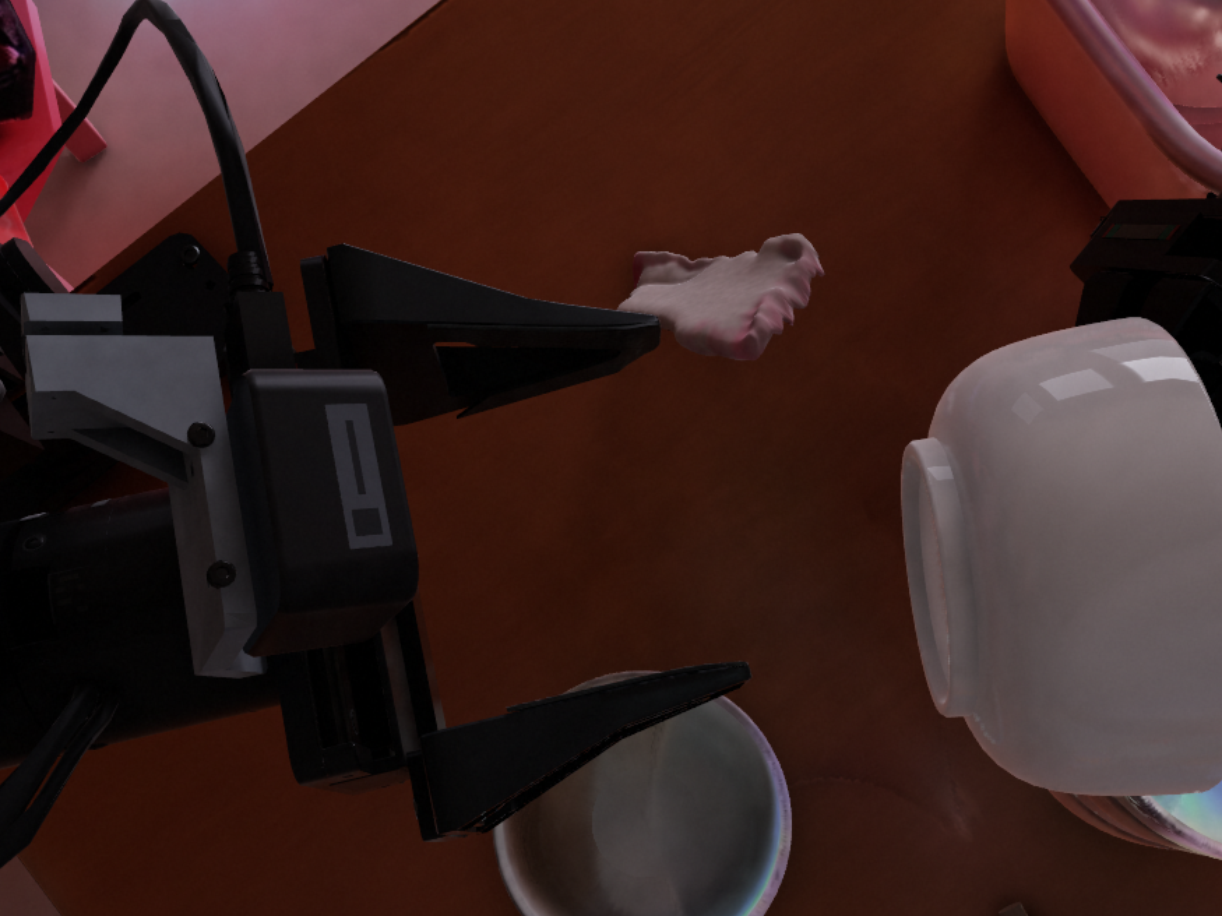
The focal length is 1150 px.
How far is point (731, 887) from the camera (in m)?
0.465
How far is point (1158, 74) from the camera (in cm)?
49.7
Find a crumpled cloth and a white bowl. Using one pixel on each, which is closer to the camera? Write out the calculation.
Crumpled cloth: at (692, 293), depth ≈ 48.3 cm
White bowl: at (1022, 619), depth ≈ 23.6 cm
Compare the depths: 23.6 < 48.3
Answer: white bowl
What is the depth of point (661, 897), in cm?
47.0
